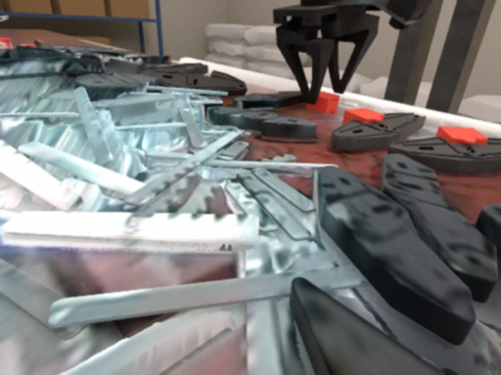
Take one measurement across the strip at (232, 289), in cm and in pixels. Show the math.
Real span ~ 10.9 cm
Edges: (49, 314), (360, 273)
Span in pixels = sqrt((360 - 49)**2 + (314 - 273)**2) = 314 px
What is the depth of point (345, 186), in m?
0.17
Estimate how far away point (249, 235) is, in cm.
13.9
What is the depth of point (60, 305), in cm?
10.1
